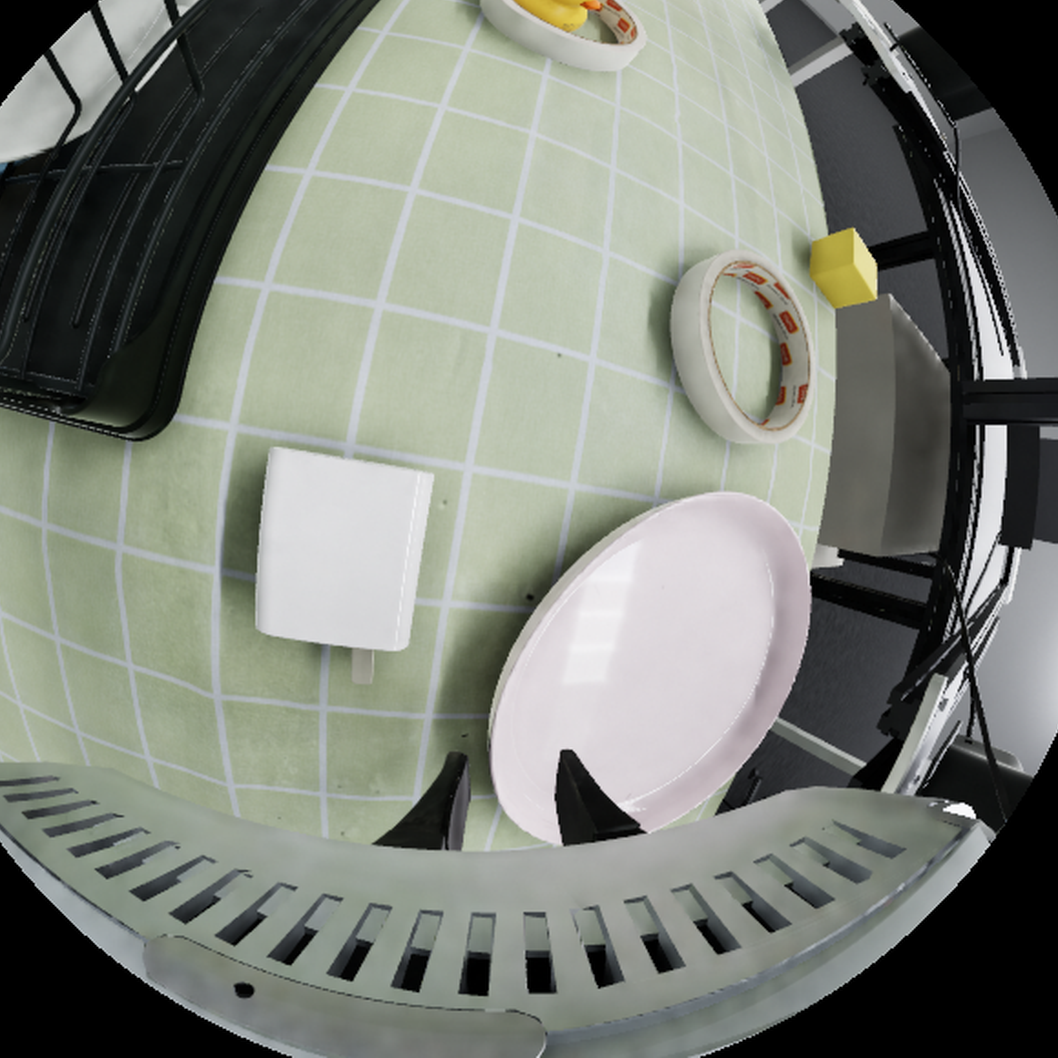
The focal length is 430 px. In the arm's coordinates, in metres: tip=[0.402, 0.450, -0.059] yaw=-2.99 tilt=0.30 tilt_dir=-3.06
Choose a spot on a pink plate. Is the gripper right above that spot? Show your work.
Pink plate: at (703, 652)
Going straight down, the gripper lands at: (493, 742)
Gap right in the picture ≈ 0.108 m
Gap up in the picture ≈ 0.013 m
Picture right, in the arm's axes = (cos(yaw), sin(yaw)) = (cos(-2.99), sin(-2.99)) = (-0.989, -0.151)
Picture up, in the arm's axes = (-sin(yaw), cos(yaw)) = (0.151, -0.989)
Move = gap right × picture right + gap up × picture up = 0.108 × (-0.989, -0.151) + 0.013 × (0.151, -0.989) = (-0.105, -0.029) m
Goal = tip + move = (0.402, 0.450) + (-0.105, -0.029) = (0.297, 0.421) m
Length of the move = √((-0.105)² + (-0.029)²) = 0.109 m
Lined up (within 0.02 m)? 0.109 ≥ 0.02, so no
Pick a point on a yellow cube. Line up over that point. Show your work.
Yellow cube: at (843, 259)
Going straight down, the gripper lands at: (493, 742)
Gap right in the picture ≈ 0.211 m
Gap up in the picture ≈ 0.226 m
Picture right, in the arm's axes = (cos(yaw), sin(yaw)) = (cos(-2.99), sin(-2.99)) = (-0.989, -0.151)
Picture up, in the arm's axes = (-sin(yaw), cos(yaw)) = (0.151, -0.989)
Move = gap right × picture right + gap up × picture up = 0.211 × (-0.989, -0.151) + 0.226 × (0.151, -0.989) = (-0.175, -0.255) m
Goal = tip + move = (0.402, 0.450) + (-0.175, -0.255) = (0.227, 0.195) m
Length of the move = √((-0.175)² + (-0.255)²) = 0.309 m
Already lined up (within 0.02 m)? 0.309 ≥ 0.02, so no
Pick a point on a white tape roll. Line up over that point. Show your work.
White tape roll: at (708, 396)
Going straight down, the gripper lands at: (493, 742)
Gap right in the picture ≈ 0.090 m
Gap up in the picture ≈ 0.132 m
Picture right, in the arm's axes = (cos(yaw), sin(yaw)) = (cos(-2.99), sin(-2.99)) = (-0.989, -0.151)
Picture up, in the arm's axes = (-sin(yaw), cos(yaw)) = (0.151, -0.989)
Move = gap right × picture right + gap up × picture up = 0.090 × (-0.989, -0.151) + 0.132 × (0.151, -0.989) = (-0.069, -0.144) m
Goal = tip + move = (0.402, 0.450) + (-0.069, -0.144) = (0.333, 0.306) m
Length of the move = √((-0.069)² + (-0.144)²) = 0.160 m
Already lined up (within 0.02 m)? 0.160 ≥ 0.02, so no
